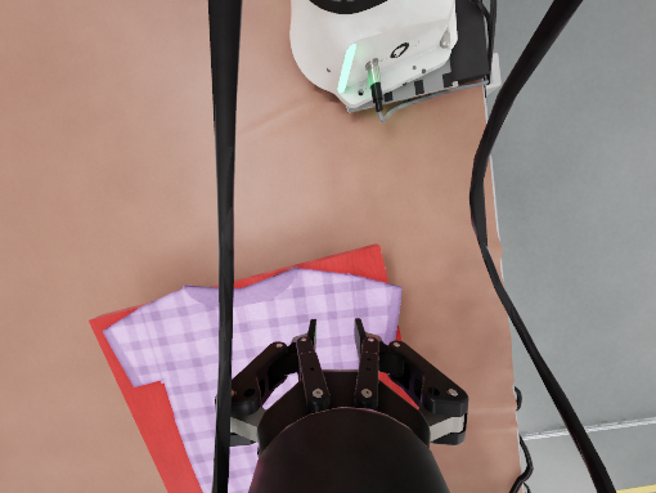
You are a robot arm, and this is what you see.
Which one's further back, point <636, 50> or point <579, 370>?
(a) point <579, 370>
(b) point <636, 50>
a
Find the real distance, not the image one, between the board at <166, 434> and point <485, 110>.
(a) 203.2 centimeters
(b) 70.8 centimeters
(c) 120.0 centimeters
b
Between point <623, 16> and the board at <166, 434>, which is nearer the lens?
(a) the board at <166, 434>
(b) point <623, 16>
a
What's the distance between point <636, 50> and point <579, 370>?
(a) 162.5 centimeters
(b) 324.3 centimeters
a
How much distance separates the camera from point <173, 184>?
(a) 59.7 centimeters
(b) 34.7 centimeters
b
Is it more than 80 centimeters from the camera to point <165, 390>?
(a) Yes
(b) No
b
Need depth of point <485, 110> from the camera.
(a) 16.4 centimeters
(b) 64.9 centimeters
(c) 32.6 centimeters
c
